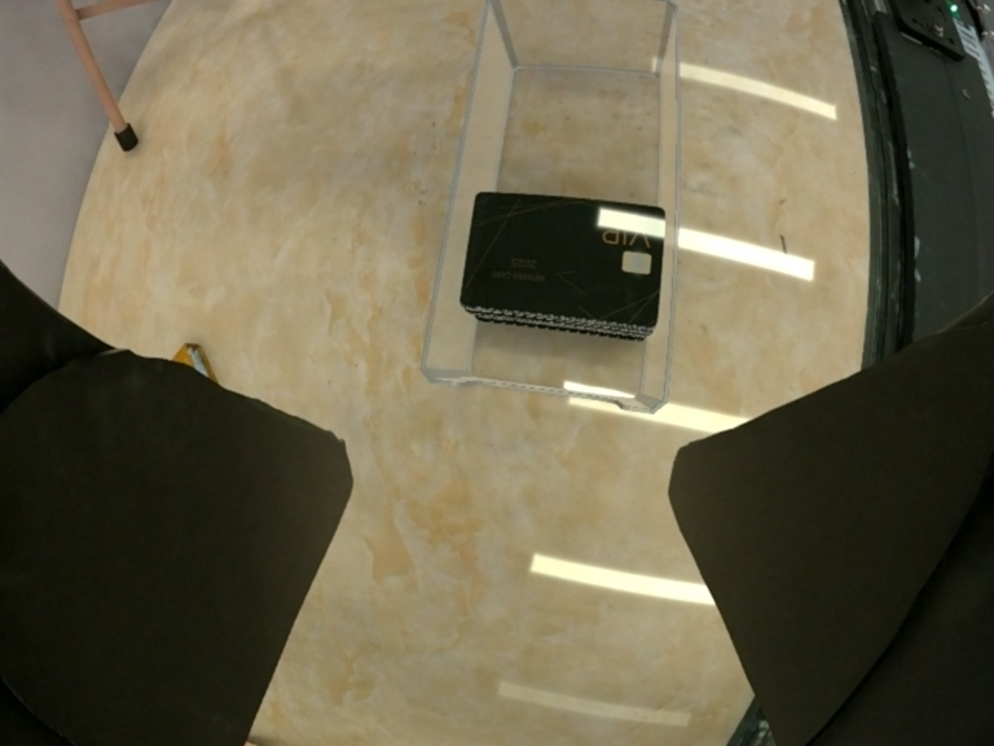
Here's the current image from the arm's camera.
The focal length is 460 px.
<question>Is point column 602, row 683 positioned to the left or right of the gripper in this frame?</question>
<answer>Right.</answer>
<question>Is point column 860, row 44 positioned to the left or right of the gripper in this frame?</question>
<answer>Right.</answer>
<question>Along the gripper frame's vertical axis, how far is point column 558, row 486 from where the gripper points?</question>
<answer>0.105 metres down.</answer>
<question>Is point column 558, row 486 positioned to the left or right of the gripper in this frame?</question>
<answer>Right.</answer>
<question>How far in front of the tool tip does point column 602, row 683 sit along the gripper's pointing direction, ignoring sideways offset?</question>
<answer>About 0.052 metres.</answer>
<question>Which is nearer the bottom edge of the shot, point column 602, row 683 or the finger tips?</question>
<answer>Point column 602, row 683.</answer>
